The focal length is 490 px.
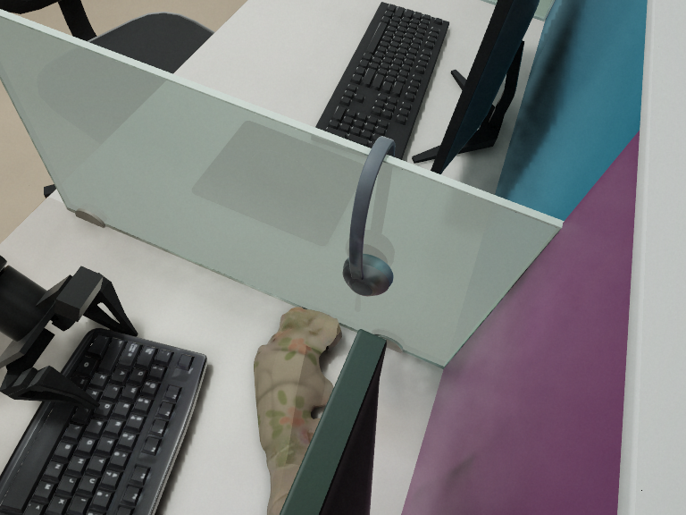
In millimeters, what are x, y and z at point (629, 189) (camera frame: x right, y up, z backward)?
(164, 39, -288)

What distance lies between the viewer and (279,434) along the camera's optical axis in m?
0.532

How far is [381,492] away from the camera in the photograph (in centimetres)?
54.1

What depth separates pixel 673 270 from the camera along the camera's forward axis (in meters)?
0.231

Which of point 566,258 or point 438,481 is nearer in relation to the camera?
point 566,258

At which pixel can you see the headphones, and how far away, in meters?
(363,279), 0.486 meters

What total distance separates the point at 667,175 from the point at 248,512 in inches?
18.80

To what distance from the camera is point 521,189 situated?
0.614 m

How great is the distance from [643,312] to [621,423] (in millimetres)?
48

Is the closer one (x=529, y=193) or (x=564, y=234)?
(x=564, y=234)

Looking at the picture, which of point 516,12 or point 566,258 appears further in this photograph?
point 516,12

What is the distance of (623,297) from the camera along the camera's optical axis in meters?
0.242

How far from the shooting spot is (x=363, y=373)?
0.210 m

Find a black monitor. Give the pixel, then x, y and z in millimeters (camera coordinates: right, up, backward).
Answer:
[347,415], at (2, -64, -200)

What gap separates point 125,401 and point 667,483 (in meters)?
0.508

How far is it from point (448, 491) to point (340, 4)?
0.994 m

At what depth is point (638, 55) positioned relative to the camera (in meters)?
0.378

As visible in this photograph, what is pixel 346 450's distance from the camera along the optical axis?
19.3 cm

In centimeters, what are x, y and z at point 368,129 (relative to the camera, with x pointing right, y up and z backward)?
(4.2, 21.4, -82.8)
